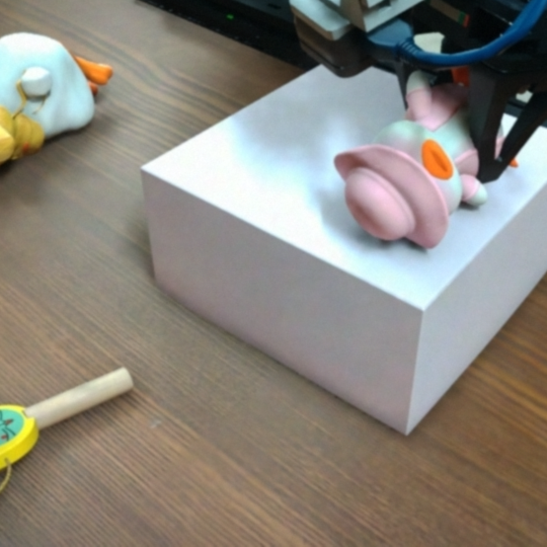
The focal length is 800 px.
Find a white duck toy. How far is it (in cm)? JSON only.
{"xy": [400, 197], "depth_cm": 36.8}
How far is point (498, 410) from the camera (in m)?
0.442
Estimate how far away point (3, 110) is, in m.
0.579
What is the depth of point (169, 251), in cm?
47.5
